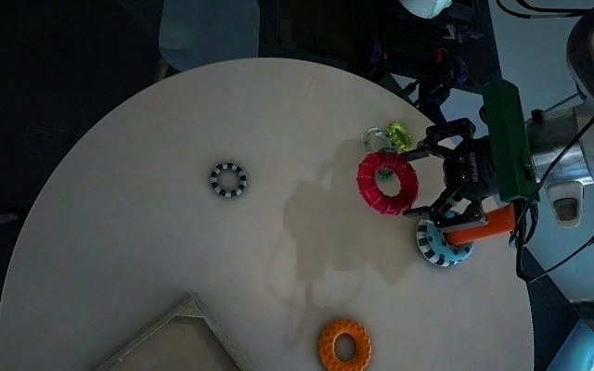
Need to know the nearer one: the orange ring near 342,326 or the surface at 401,147. Return JSON.
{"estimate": "orange ring near 342,326"}

Camera distance of the red ring near 386,161 in m? Return JSON.
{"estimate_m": 0.571}

What distance is the clear ring rattle near 367,148 from the camera at in m? Return JSON.
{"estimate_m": 0.791}

